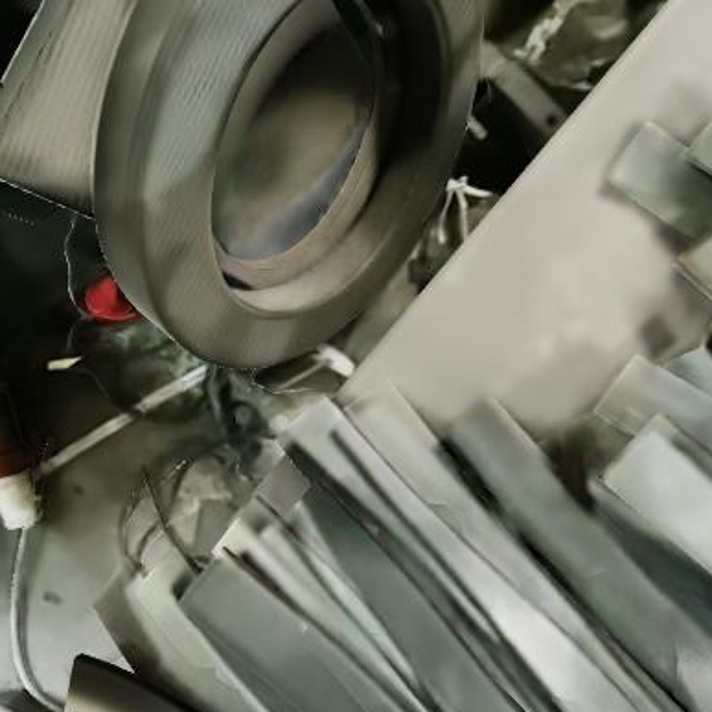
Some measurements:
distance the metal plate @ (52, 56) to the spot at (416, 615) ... 47 cm
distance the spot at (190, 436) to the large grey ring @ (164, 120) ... 58 cm
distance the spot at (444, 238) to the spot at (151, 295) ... 46 cm
